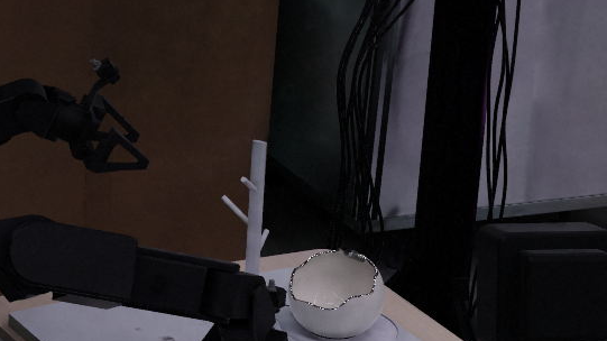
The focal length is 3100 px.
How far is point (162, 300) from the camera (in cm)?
390.9
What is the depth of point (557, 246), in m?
3.003
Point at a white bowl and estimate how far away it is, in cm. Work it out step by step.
Location: (324, 303)
Edges: (293, 315), (380, 272)
Span in the image = √((380 - 293)² + (315 - 272)²) = 97 px
True span ≈ 13.3 cm
Distance from the camera = focal length × true span / span in the image = 3100 × 13.3 / 97 = 425.1 cm
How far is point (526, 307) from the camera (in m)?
2.973
